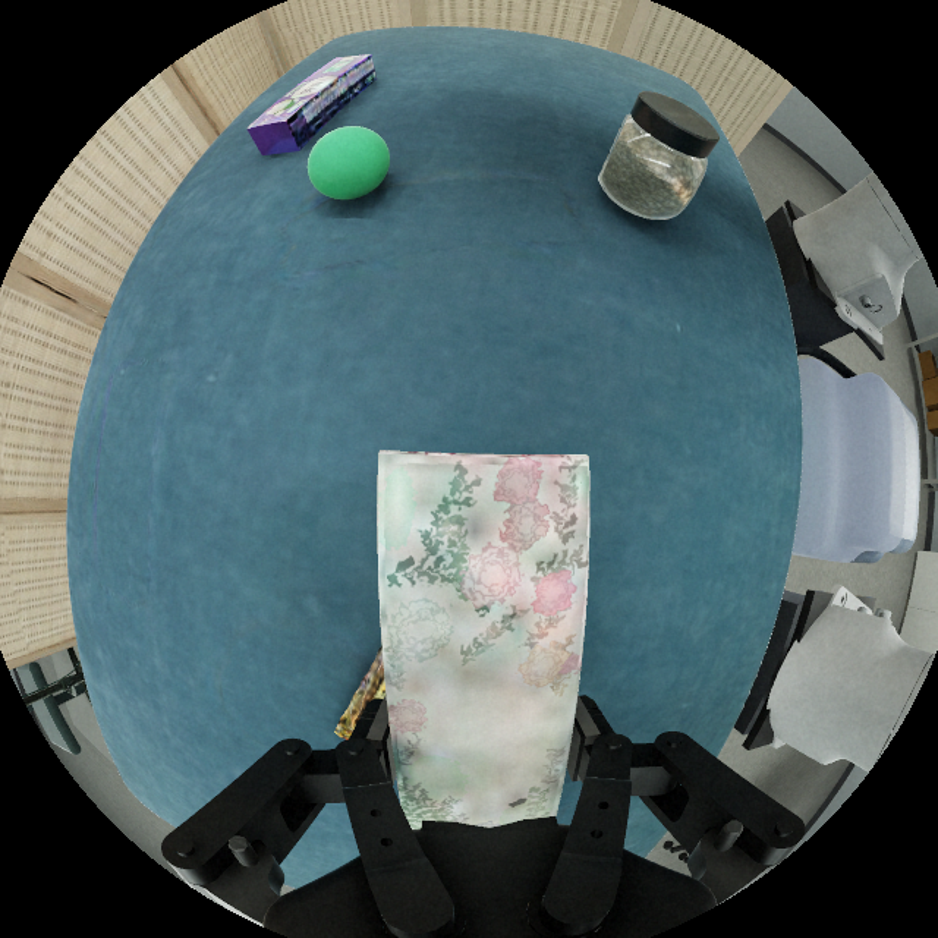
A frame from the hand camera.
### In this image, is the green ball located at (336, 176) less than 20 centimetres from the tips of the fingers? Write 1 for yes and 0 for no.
0

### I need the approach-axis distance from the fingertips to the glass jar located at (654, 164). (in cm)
1.0 centimetres

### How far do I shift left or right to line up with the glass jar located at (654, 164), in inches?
4.8 inches right

